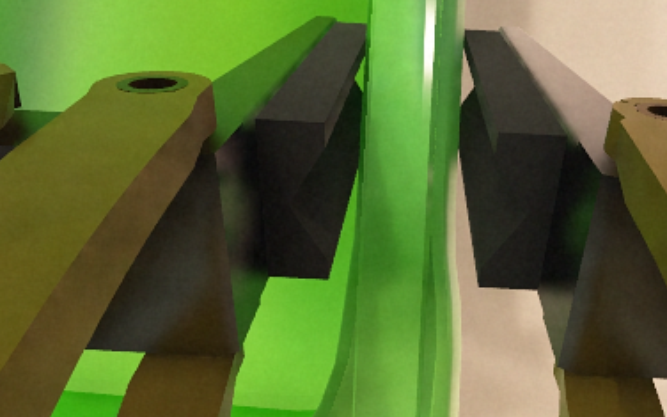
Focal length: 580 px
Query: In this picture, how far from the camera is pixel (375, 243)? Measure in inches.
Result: 3.7
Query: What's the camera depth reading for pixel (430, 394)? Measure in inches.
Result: 3.5
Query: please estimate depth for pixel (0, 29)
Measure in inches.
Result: 8.3
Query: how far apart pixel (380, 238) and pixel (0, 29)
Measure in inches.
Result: 6.9
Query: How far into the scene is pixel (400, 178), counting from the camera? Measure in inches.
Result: 3.7
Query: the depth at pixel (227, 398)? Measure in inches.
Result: 2.3
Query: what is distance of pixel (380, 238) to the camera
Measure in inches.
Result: 3.7
